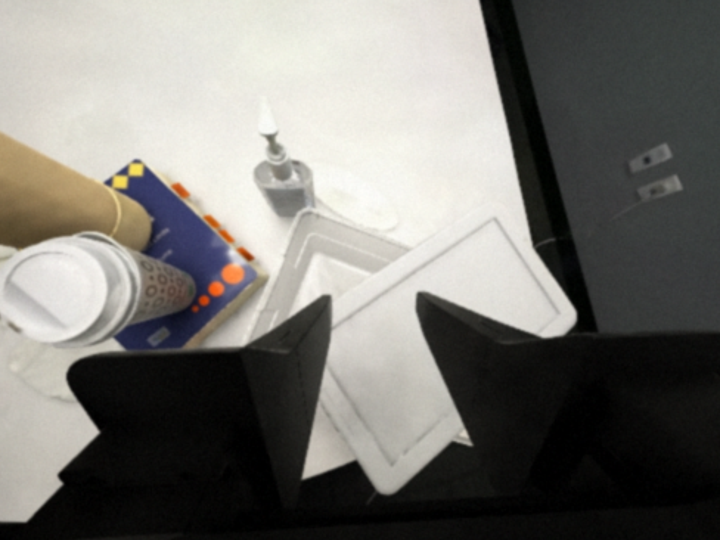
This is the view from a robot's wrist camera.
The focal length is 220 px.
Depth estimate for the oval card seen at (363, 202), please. roughly 398 mm
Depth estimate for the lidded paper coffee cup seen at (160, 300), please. roughly 217 mm
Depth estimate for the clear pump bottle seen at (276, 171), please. roughly 255 mm
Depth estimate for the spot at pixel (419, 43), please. roughly 478 mm
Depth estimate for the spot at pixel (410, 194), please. roughly 419 mm
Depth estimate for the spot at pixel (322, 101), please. roughly 420 mm
